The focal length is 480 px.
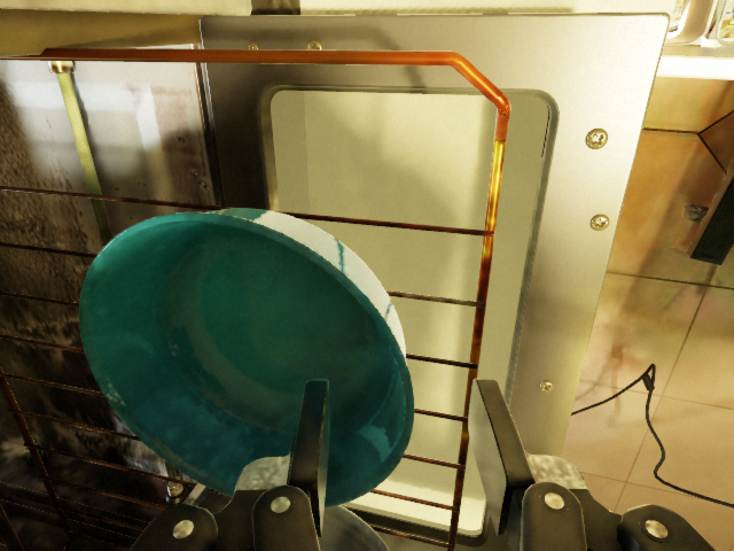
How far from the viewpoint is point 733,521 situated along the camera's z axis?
149.2cm

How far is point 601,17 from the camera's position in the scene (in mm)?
181

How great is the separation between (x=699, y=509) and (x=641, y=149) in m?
1.17

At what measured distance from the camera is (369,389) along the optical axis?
18.8cm

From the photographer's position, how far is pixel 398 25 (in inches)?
7.83

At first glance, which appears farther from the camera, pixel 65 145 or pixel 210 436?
pixel 65 145

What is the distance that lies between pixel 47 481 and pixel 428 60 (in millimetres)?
336

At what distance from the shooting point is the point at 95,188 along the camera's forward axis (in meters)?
0.27

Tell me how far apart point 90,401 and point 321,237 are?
1.083 ft

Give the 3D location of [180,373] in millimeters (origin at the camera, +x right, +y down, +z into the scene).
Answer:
(-77, 41, 201)

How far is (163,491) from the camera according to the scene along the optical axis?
0.39 meters

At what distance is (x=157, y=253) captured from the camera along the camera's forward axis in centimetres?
17.1

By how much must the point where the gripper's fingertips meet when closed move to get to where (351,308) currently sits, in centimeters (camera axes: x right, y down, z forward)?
(-1.6, -2.6, 2.8)

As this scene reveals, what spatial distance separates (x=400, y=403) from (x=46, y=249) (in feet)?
0.55

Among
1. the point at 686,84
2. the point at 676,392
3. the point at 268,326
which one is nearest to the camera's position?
the point at 268,326

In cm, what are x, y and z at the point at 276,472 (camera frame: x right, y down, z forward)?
(-2.1, 4.7, 11.5)

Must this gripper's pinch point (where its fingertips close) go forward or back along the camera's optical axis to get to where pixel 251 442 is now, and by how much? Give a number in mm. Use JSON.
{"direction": "forward", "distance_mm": 52}

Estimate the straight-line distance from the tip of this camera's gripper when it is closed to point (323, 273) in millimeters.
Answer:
53

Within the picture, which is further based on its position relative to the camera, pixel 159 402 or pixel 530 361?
pixel 530 361

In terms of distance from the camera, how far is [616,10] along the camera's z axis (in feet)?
0.77

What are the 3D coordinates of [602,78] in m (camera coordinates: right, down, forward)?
(0.093, -0.077, 0.190)

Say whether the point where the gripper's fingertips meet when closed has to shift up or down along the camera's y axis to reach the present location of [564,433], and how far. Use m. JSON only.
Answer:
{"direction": "down", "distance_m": 0.050}

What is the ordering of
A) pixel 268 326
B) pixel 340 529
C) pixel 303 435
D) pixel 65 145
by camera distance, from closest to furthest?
1. pixel 303 435
2. pixel 268 326
3. pixel 340 529
4. pixel 65 145

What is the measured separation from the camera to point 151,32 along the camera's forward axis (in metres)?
0.19

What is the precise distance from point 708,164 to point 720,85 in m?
0.17

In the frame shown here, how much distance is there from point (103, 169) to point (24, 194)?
68 millimetres

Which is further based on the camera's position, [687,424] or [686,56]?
[687,424]
